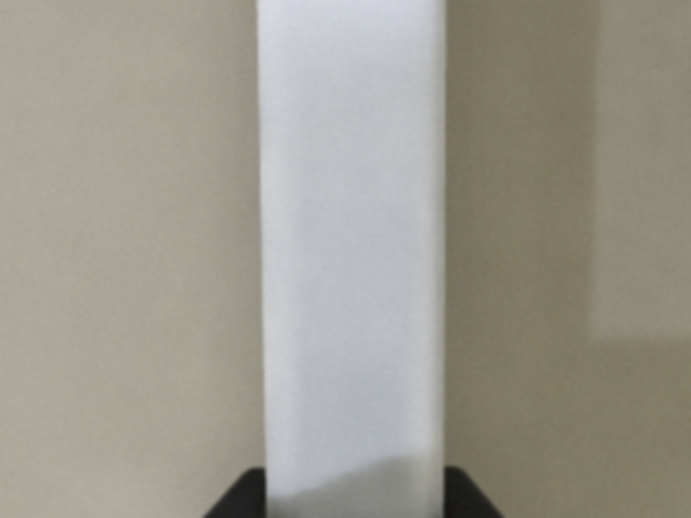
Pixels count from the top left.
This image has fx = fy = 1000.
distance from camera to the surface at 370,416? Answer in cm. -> 9.4 cm.
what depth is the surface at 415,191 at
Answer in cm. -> 9.4 cm.
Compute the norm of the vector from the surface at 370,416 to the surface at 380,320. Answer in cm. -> 0.9 cm.
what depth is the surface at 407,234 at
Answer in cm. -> 9.4 cm.
